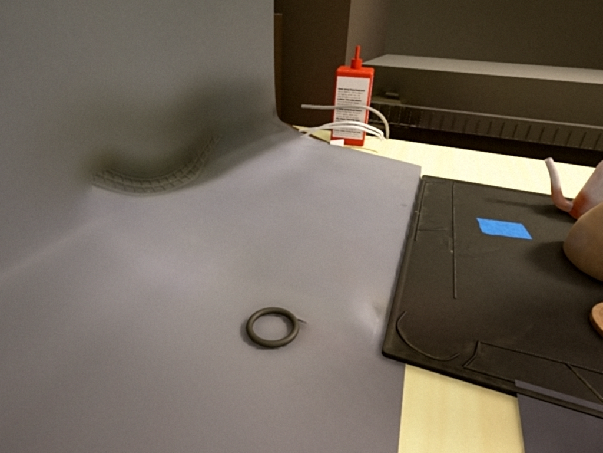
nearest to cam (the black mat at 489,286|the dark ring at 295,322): dark ring
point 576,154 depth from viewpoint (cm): 69
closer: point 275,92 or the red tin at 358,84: red tin at 358,84
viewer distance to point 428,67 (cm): 76
